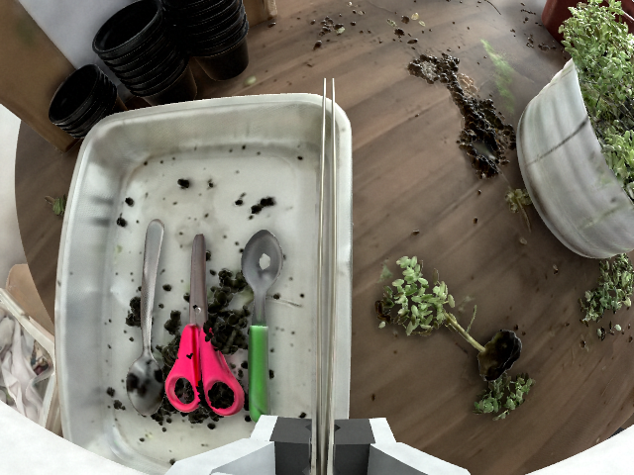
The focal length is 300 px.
In this picture, how far from the camera is the rooted green cutting at (x=502, y=353), in cm? No need to be exact. Answer: Approximately 17 centimetres.
How far must the end effector travel sideways and vertically to aim directly at pixel (x=542, y=304), in cm? No need to be exact. Answer: Adjust 18 centimetres to the right and 2 centimetres up.
Along the approach direction, how far is the pink handled scissors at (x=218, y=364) past the fingertips, in cm? No need to be exact. Answer: 11 centimetres in the pointing direction.
What distance along the pointing axis separates the jaws from pixel (x=89, y=230), in cm? No need to be exact. Answer: That'd be 10 centimetres.
how far ahead along the gripper direction is pixel (x=542, y=304)
I need it in cm. No need to be exact. Answer: That'd be 13 centimetres.
Which direction and how far sideways to align the fingertips with the rooted green cutting at (x=502, y=353), in cm? No need to be exact. Answer: Around 12 centimetres to the right.
Estimate the distance between the fingertips and pixel (x=360, y=374). I need it in cm. No need to be exact. Answer: approx 13 centimetres
